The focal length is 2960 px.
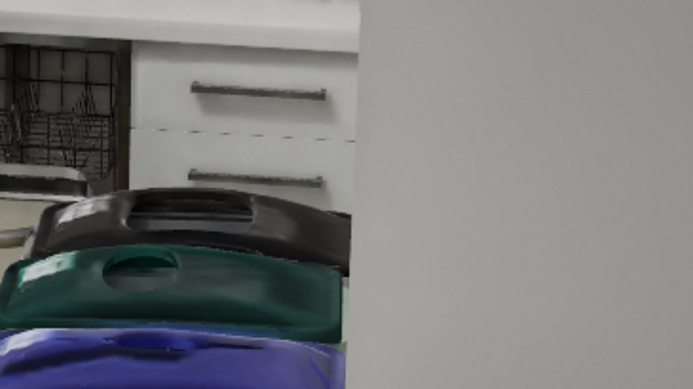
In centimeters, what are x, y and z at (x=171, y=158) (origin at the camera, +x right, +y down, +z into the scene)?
(-31.3, -6.5, 529.7)

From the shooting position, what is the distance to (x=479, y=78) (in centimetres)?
381.0

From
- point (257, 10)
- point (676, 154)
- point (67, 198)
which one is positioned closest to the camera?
point (676, 154)

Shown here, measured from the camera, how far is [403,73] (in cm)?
381.6

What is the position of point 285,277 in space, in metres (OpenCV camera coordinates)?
(-0.092, 0.127, 4.501)

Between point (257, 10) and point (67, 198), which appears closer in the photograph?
point (67, 198)

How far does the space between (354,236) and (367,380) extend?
0.203m

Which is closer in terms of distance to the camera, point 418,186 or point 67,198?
point 418,186

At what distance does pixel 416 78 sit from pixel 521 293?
0.321m

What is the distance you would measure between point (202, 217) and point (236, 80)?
1.423 feet

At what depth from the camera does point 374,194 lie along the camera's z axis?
3.868 m

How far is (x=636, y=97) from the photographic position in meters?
3.802

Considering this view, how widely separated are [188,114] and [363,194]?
1.441 m

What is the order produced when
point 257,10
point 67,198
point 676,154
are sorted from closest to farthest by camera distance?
point 676,154
point 67,198
point 257,10

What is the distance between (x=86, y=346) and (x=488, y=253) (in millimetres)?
631

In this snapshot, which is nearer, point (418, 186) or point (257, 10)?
point (418, 186)

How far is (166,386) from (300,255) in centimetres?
61.8

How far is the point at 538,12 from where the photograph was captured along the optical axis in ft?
12.397

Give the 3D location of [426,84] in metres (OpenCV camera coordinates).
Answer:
(0.103, -0.142, 3.818)

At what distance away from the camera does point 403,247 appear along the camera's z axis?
3887 millimetres

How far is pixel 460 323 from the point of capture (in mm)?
3912

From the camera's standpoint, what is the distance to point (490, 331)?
391.2 cm

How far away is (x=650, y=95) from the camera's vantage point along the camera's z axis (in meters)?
3.800
